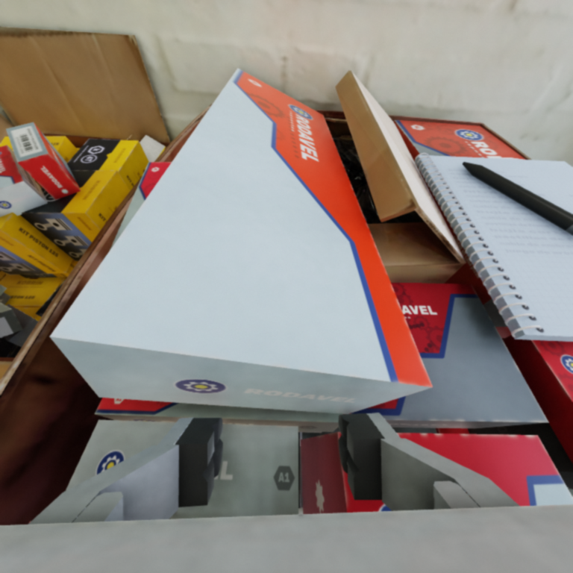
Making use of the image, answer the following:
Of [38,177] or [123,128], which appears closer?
[38,177]

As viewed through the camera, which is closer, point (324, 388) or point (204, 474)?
point (204, 474)

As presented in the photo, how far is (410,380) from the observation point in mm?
88

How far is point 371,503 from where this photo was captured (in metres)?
0.09

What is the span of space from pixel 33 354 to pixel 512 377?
0.880 feet

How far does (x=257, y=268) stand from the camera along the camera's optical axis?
0.297ft

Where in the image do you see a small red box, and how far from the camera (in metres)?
(63,180), 0.219 metres

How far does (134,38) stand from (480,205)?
1.412 feet

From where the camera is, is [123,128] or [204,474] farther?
[123,128]

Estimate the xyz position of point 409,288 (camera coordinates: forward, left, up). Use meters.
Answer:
(0.179, -0.097, -0.001)

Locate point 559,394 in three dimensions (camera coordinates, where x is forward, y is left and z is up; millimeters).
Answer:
(134, -161, -64)

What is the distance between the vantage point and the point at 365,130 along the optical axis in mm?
194

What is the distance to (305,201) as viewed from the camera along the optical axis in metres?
0.14

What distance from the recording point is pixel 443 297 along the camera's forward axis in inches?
6.87

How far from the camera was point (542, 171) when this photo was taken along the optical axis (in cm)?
23.1

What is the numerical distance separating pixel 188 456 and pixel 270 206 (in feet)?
0.36

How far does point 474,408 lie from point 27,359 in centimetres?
23.8

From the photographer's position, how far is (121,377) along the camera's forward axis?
0.243ft
